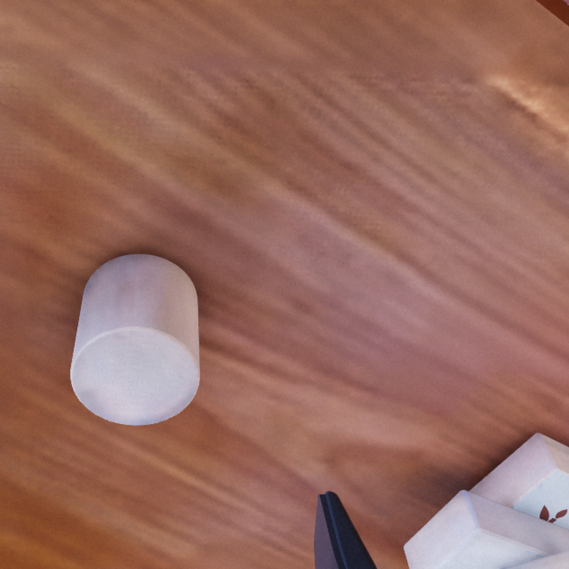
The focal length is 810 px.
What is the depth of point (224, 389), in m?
0.23
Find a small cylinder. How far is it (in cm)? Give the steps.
Location: (114, 361)
Edges: (135, 254), (135, 424)
Size in pixels = 424 - 254 = 170 px
Physical size ≈ 4.1 cm
Distance from the camera = focal length × physical size / size in pixels = 810 × 4.1 / 170 = 19.5 cm
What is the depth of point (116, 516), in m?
0.26
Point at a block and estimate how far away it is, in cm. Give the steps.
Location: (568, 495)
Edges: (541, 519), (568, 447)
Size in pixels = √((568 - 541)² + (519 - 447)²) = 77 px
Physical size ≈ 2.2 cm
Distance from the camera = focal length × physical size / size in pixels = 810 × 2.2 / 77 = 23.1 cm
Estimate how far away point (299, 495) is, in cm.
25.2
